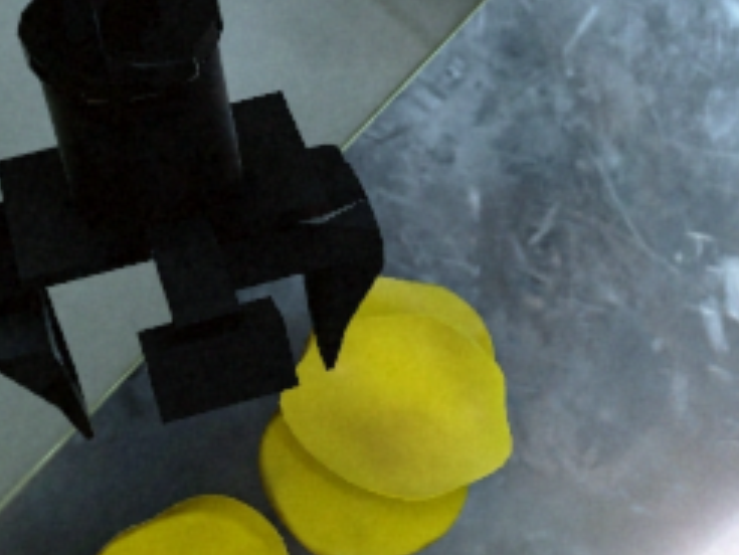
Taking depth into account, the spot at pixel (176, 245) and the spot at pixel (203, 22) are 6.8 cm apart.
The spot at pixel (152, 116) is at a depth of 53.7 cm.
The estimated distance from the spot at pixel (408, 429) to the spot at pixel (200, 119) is 20.0 cm.
